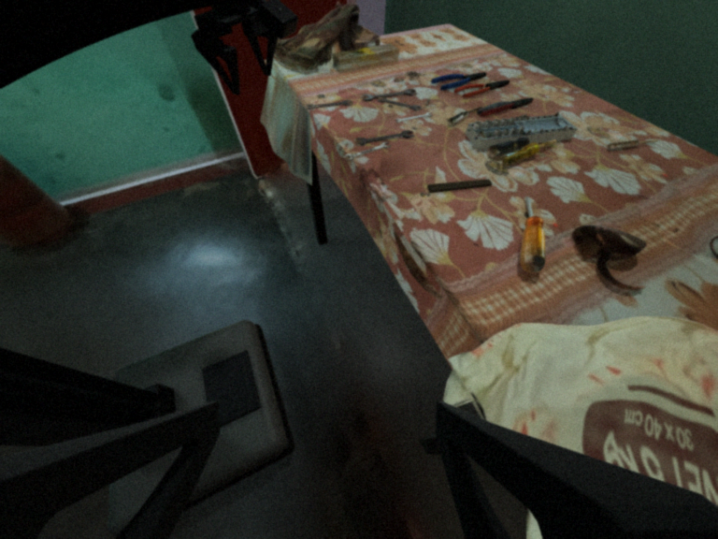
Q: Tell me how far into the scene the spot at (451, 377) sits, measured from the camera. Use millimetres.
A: 290 millimetres
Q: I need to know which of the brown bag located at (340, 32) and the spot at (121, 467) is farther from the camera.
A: the brown bag located at (340, 32)
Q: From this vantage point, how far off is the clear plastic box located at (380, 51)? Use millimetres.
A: 725 millimetres
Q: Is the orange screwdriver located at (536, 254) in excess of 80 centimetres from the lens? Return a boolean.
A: false
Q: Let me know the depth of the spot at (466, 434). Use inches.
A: 3.2 inches
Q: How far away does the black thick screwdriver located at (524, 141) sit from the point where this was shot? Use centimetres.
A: 50.8 centimetres
